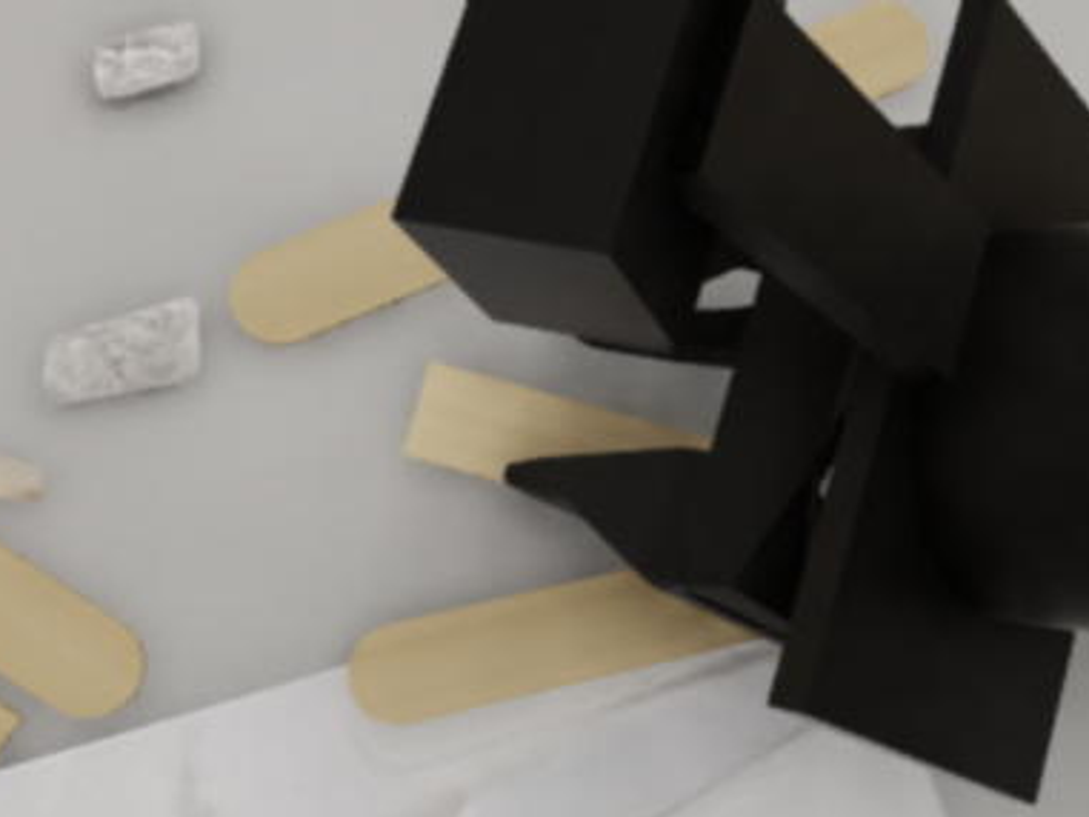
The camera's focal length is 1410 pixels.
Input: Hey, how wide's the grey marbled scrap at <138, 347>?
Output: 1.4 centimeters
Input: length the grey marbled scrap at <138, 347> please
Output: 2.8 centimeters
